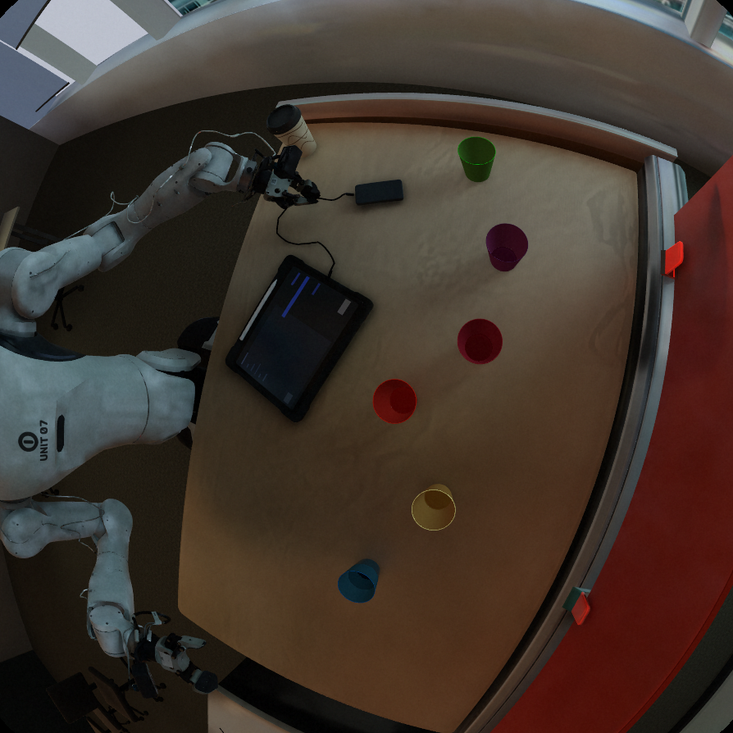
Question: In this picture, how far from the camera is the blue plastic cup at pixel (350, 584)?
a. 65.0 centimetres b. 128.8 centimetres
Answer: a. 65.0 centimetres

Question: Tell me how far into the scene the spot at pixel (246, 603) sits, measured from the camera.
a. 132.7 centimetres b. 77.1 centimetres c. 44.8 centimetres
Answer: b. 77.1 centimetres

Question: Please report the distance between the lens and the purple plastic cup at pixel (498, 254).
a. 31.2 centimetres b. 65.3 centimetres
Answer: b. 65.3 centimetres

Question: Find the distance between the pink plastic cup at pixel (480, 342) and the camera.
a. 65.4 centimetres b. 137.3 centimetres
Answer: a. 65.4 centimetres

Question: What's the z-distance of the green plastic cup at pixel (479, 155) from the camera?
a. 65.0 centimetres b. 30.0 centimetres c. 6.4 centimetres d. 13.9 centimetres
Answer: a. 65.0 centimetres

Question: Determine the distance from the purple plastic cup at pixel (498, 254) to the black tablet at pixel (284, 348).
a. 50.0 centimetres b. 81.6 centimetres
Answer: a. 50.0 centimetres

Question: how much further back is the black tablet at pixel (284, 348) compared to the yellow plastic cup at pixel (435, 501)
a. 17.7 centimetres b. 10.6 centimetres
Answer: b. 10.6 centimetres

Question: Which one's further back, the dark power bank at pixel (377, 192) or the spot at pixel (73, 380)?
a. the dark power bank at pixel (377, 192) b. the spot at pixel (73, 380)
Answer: a. the dark power bank at pixel (377, 192)

